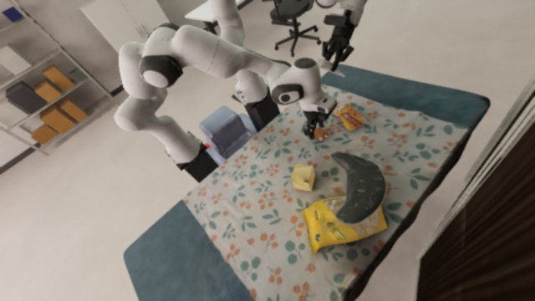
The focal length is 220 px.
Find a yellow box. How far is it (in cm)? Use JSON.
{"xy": [307, 176], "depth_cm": 79.5}
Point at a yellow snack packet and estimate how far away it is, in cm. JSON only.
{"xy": [349, 112], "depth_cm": 98.7}
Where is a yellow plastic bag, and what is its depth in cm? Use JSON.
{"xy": [325, 237], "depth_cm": 68.0}
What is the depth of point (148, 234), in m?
0.94
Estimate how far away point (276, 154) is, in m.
0.99
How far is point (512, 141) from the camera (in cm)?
43.3
